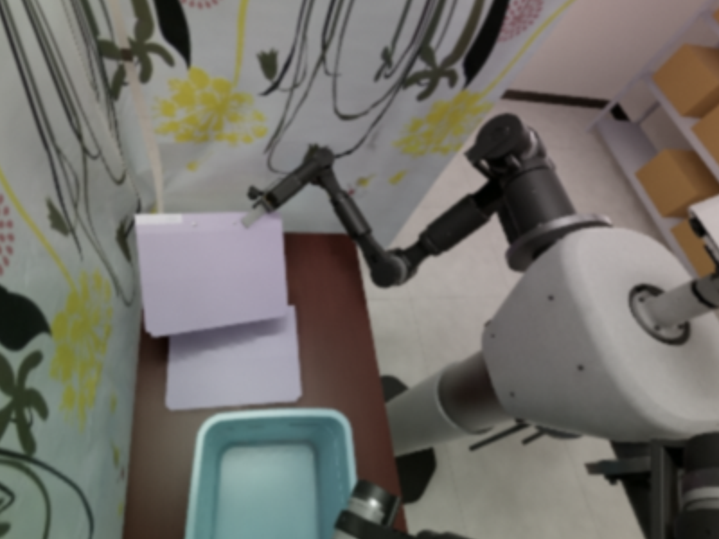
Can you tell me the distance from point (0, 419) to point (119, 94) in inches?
22.86

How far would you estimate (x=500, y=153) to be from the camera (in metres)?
0.79

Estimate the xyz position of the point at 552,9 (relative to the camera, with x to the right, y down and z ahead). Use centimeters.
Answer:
(36.8, -50.2, 81.5)

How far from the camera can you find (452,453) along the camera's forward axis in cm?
178.4

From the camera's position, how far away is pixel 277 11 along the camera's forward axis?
0.69 m

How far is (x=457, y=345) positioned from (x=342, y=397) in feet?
3.80

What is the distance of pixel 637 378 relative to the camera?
0.53m

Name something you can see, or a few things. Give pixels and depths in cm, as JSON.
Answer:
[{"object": "purple folder", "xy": [220, 261], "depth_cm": 87.0}]

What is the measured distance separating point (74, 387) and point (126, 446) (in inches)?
14.10

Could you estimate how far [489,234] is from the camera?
2.50 meters

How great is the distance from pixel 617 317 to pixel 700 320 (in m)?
0.14

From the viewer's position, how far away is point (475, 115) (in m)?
1.06

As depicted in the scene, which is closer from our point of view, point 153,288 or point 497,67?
point 153,288

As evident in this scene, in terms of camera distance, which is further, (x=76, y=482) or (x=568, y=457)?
(x=568, y=457)

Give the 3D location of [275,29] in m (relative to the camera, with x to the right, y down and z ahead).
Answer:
(-0.155, -0.435, 0.716)

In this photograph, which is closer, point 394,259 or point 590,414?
point 590,414

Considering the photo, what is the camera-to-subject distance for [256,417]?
73.6 cm

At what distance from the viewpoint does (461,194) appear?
8.542 feet
